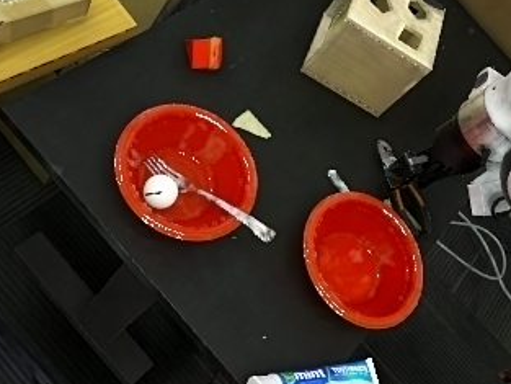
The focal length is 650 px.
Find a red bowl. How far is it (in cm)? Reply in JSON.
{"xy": [358, 268], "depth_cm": 86.2}
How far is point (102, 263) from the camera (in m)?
1.467
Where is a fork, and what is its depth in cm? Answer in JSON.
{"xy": [257, 226], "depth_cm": 75.3}
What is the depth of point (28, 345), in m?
1.321
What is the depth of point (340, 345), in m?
0.801
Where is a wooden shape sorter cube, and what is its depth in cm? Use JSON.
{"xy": [395, 48], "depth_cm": 89.7}
